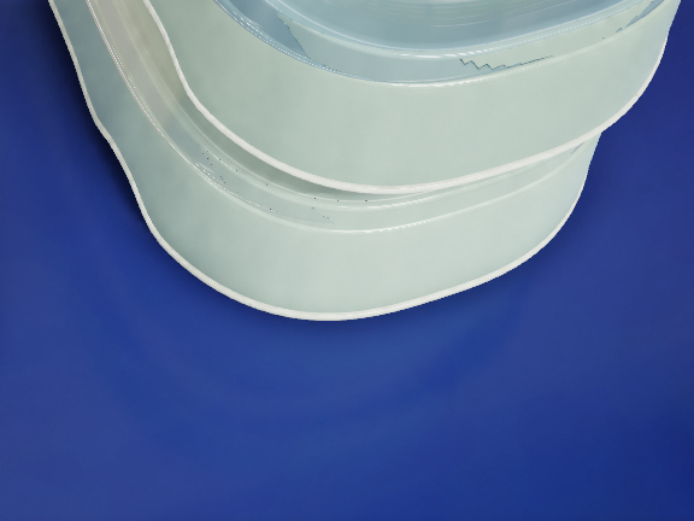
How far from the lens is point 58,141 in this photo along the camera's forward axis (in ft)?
1.494

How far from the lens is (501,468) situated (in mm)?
442

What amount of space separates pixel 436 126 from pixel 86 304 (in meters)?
0.085

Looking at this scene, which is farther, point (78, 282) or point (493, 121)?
point (78, 282)

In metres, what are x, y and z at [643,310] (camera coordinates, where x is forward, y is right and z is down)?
(0.461, 0.054, 0.009)

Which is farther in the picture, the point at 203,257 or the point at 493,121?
the point at 203,257

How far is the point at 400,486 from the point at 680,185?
83 millimetres

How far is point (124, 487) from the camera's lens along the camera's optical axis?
42.9 centimetres

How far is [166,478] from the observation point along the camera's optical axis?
43.1 cm

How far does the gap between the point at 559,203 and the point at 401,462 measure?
5.4cm

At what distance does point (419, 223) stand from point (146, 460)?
2.42 inches

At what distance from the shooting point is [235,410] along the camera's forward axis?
1.438 feet

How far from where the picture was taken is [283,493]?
433 mm

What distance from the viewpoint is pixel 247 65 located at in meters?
0.386

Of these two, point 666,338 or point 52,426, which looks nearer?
point 52,426

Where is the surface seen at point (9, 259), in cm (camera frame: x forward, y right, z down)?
(44.3, -5.9, 0.0)

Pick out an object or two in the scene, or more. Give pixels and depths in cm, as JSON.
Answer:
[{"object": "green soap dish", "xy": [439, 141], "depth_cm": 39.3}, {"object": "pale green container", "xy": [264, 158], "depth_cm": 40.0}]

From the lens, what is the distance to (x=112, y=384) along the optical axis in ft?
1.432
